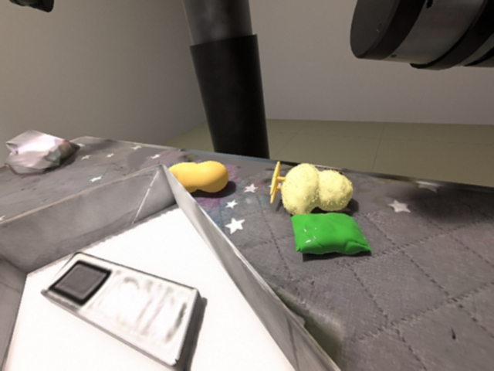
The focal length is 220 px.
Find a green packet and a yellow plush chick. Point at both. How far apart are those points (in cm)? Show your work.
Green packet: at (325, 230), depth ≈ 21.1 cm
Yellow plush chick: at (309, 194), depth ≈ 24.4 cm
Difference in the image plane ≈ 3.3 cm
Depth difference = 24.4 - 21.1 = 3.3 cm
Straight-line distance = sqrt(difference in the image plane^2 + depth difference^2) = sqrt(3.3^2 + 3.3^2) = 4.7 cm
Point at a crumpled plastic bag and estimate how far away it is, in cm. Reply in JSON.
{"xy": [45, 149], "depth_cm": 50.6}
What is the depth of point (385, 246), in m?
0.22
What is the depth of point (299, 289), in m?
0.19
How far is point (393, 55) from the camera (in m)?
0.16
